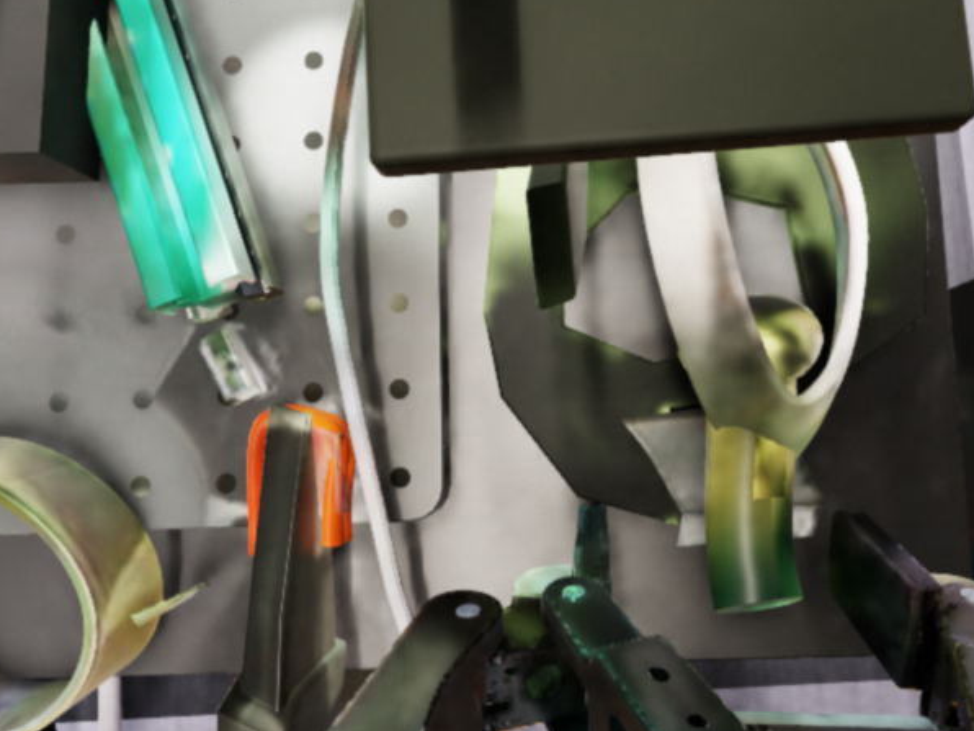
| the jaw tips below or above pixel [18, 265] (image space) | below |
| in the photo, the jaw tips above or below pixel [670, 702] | above |
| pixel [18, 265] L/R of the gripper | left |
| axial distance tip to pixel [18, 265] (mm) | 38 |
